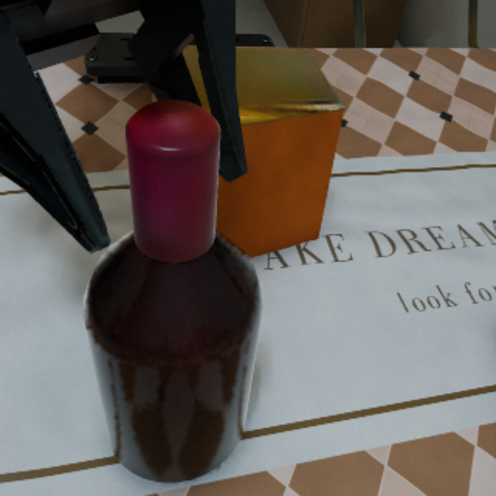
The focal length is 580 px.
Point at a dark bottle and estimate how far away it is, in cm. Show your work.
Pixel: (203, 337)
Opposite edges: (91, 359), (255, 353)
Size in pixels = √((255 − 91)² + (359 − 353)²) = 164 px
Actual size ≈ 7.1 cm
Depth = focal length × actual size ÷ size in pixels = 580 × 7.1 ÷ 164 = 25.1 cm
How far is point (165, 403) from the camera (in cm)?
25.3
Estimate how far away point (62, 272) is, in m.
0.400
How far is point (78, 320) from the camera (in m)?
0.376
